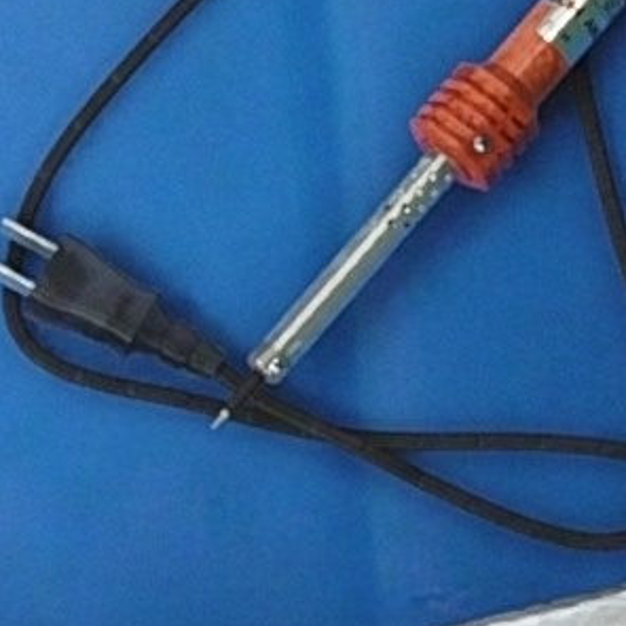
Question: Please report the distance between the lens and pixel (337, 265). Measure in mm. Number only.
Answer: 1029

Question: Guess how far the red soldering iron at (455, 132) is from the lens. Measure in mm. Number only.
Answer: 1030

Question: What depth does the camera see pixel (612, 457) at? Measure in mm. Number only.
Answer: 1037

